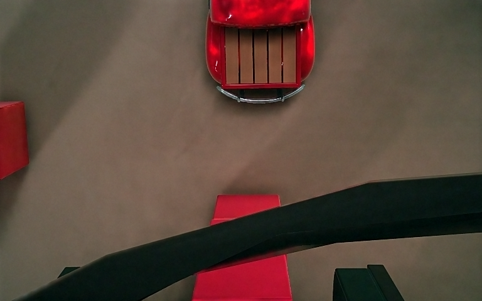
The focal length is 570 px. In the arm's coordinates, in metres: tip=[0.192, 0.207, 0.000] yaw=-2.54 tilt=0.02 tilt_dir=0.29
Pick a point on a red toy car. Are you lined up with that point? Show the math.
Red toy car: pixel (244, 52)
Spot straight below the gripper: (226, 276)
Offset right in the picture ≈ 0.006 m
Offset up in the picture ≈ 0.074 m
Picture right, in the arm's axes = (cos(yaw), sin(yaw)) = (cos(-2.54), sin(-2.54)) = (-0.824, -0.566)
Picture up, in the arm's axes = (-sin(yaw), cos(yaw)) = (0.566, -0.824)
Move = offset right × picture right + offset up × picture up = 0.006 × (-0.824, -0.566) + 0.074 × (0.566, -0.824) = (0.037, -0.064) m
New position = tip + move = (0.192, 0.207) + (0.037, -0.064) = (0.229, 0.143) m
Length of the move = √(0.037² + (-0.064)²) = 0.074 m
Lined up (within 0.02 m)? 0.074 ≥ 0.02, so no
